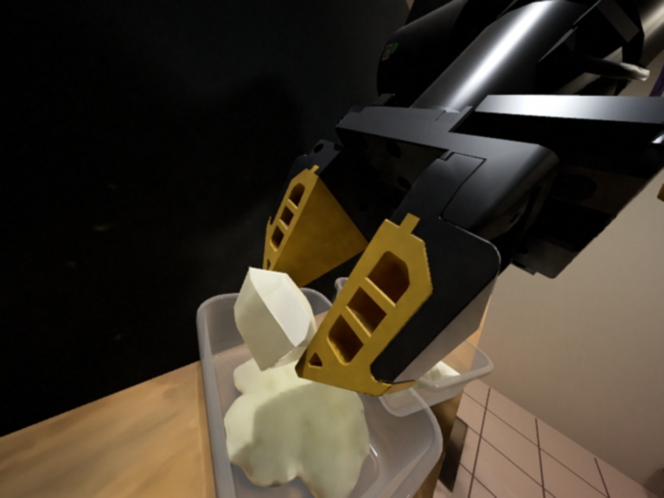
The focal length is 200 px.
is the pale faceted chunk located at (274, 297) more distant from the lens than pixel (12, 466)
=> No.
depth of pixel (238, 404)
(in inches)
=> 5.7 inches.
Tell me how far into the scene pixel (67, 402) sits, measured from the camera. (in inches)
=> 5.5 inches.
Along the viewing direction, how far away is pixel (274, 7)? (in inches)
=> 5.5 inches.
Which one's nearer, pixel (658, 31) or pixel (125, 240)?
=> Pixel (658, 31).
What's the camera's distance to pixel (243, 13)? (in inches)
=> 5.1 inches.
Tell me the distance between pixel (125, 240) and the pale faceted chunk located at (274, 297). (in inches)
=> 5.1 inches.
how far is it pixel (12, 466) to pixel (658, 31)
(in inches)
=> 12.7 inches.
